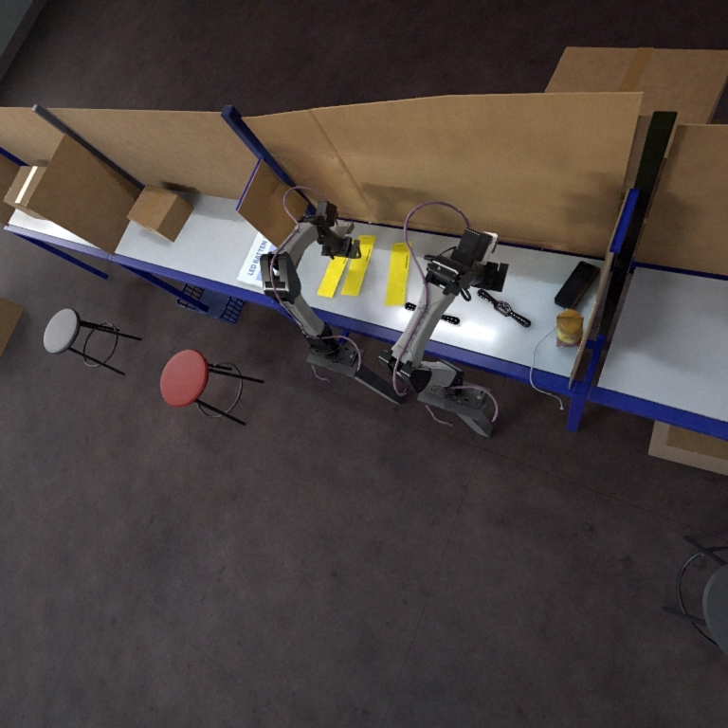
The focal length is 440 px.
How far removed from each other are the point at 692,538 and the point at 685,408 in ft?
2.735

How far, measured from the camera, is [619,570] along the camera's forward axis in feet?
5.638

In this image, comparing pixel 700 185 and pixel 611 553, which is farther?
pixel 611 553

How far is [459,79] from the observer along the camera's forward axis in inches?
106.45

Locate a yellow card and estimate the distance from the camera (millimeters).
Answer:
(359, 266), 1687 millimeters

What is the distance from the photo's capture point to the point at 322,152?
1405mm

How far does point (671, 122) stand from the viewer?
2.698 feet

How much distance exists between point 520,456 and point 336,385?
1.011m

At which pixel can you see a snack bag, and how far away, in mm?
[573, 337], 1215 mm

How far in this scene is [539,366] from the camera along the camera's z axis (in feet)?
4.370

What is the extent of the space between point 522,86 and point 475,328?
74.41 inches

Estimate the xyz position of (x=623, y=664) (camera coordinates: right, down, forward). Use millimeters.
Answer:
(960, 1115, 1635)

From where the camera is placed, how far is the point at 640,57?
1.476 m

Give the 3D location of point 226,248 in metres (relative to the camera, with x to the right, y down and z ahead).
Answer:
(-0.625, -0.522, 2.001)

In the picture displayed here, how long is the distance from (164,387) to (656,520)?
2310mm

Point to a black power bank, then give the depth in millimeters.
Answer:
[568,293], 1325 millimeters

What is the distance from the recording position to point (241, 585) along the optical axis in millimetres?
2316

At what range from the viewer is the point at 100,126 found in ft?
6.145

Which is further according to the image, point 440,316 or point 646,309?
point 646,309

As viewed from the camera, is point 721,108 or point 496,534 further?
point 721,108
